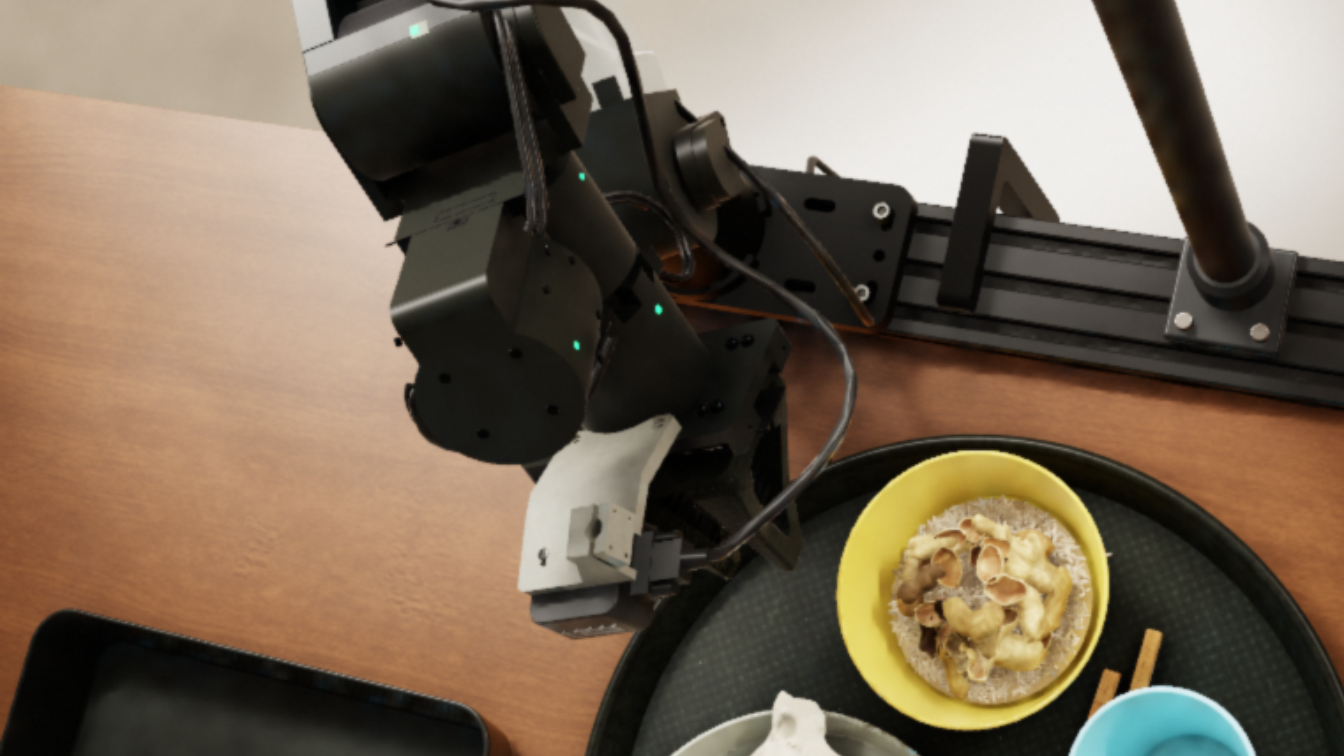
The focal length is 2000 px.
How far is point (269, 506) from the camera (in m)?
1.027
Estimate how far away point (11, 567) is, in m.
1.066
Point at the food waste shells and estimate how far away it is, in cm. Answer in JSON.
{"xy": [977, 661], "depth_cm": 85.8}
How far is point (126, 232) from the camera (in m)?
1.090
